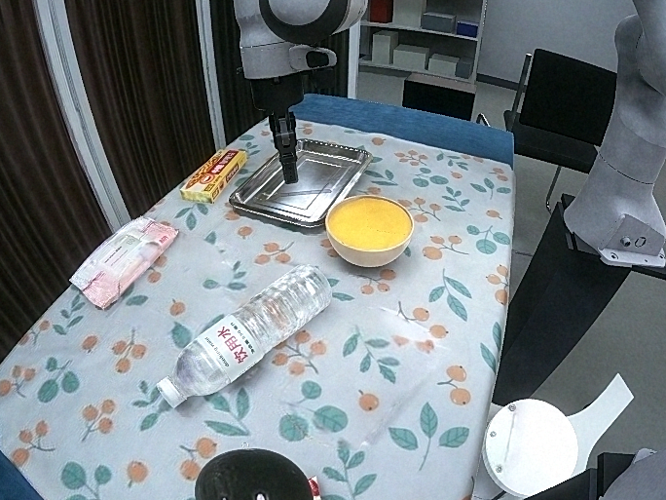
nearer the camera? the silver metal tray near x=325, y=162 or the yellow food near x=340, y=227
The yellow food.
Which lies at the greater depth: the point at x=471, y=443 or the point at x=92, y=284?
The point at x=92, y=284.
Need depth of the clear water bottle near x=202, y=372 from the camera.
Roughly 329 millimetres.
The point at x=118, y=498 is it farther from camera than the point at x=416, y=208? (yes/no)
No.
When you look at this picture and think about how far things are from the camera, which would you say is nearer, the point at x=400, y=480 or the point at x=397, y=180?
The point at x=400, y=480.
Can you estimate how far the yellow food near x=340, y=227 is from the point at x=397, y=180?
Roughly 218 millimetres.
